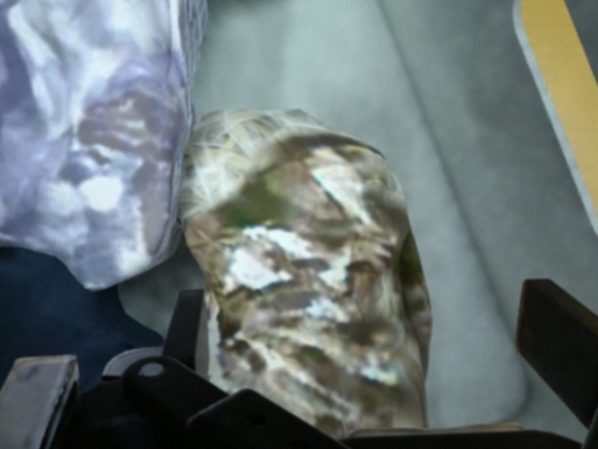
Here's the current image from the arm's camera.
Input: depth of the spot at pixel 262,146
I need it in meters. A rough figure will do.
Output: 0.22 m.
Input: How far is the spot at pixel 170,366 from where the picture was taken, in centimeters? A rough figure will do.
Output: 11 cm.
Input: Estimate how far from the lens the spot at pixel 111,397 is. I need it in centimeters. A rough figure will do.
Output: 11 cm.
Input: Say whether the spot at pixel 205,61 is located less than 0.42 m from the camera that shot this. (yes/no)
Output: Yes.
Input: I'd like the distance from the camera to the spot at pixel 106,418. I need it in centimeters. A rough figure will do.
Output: 10 cm.
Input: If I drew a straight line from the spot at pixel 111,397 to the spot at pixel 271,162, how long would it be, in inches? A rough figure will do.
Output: 5 in.
